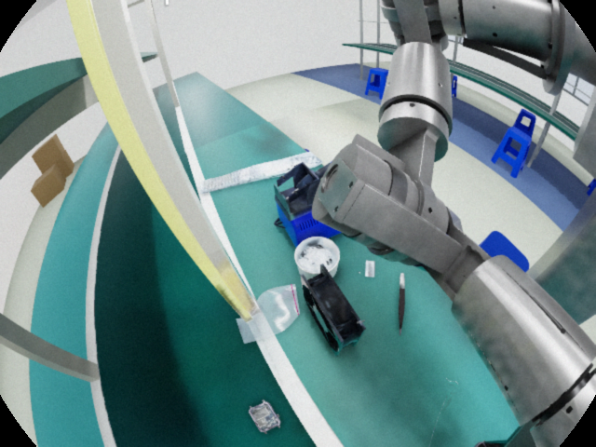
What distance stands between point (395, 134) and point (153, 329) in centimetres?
57.1

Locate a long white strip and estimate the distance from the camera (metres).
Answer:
(220,183), 0.699 metres

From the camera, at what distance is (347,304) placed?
1.024 ft

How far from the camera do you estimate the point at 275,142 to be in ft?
2.820

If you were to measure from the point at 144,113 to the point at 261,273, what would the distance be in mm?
406

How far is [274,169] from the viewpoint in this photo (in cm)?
71.9

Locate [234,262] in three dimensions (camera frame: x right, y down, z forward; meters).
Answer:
(-0.144, 0.087, 0.518)

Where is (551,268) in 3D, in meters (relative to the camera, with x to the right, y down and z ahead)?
(0.452, 0.081, 0.241)

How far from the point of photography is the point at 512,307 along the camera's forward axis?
0.322 feet

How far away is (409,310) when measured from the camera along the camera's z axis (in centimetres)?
40.4

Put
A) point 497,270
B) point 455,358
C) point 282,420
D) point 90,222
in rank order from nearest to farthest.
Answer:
point 497,270
point 282,420
point 455,358
point 90,222

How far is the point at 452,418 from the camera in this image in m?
0.248

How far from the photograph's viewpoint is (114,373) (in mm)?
336

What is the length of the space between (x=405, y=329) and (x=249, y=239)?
1.304 ft

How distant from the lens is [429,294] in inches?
16.49

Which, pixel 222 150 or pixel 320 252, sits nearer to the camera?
pixel 320 252

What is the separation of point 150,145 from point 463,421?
0.583 m

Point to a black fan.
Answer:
[347, 326]

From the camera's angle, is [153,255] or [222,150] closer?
[153,255]

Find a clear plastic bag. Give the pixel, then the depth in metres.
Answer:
(279, 302), 0.438 metres
